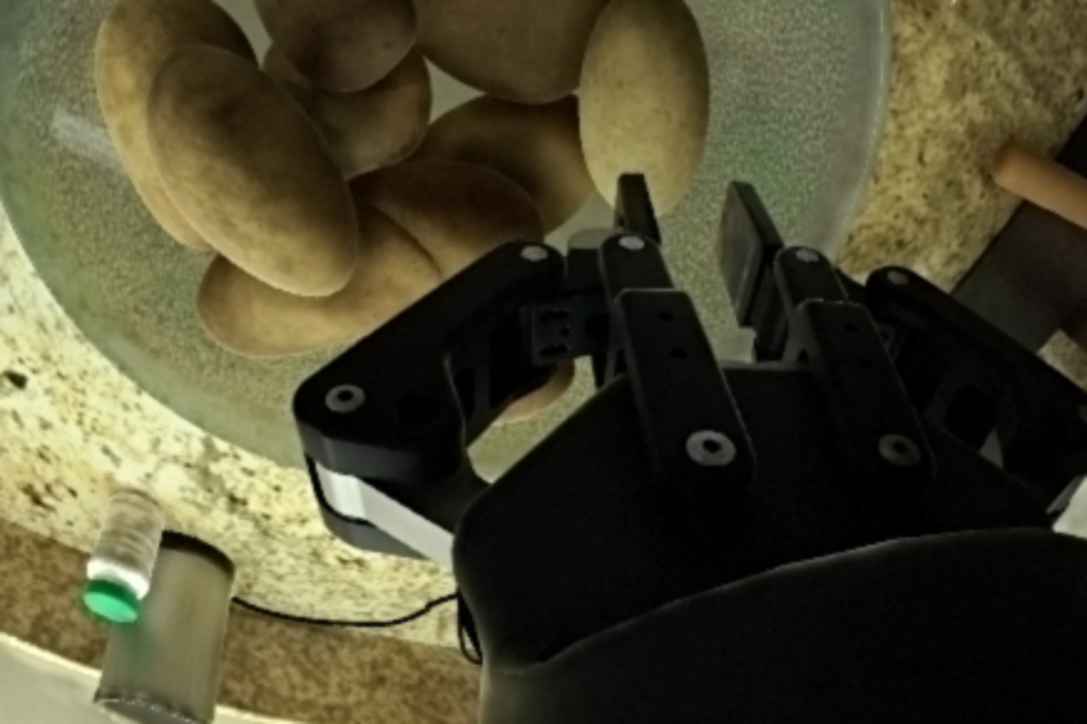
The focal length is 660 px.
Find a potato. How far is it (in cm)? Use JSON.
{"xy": [633, 73], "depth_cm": 20.5}
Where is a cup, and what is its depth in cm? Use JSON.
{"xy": [150, 682], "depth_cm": 30.1}
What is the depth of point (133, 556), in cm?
33.7
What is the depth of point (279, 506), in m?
0.399
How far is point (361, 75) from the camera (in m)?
0.183
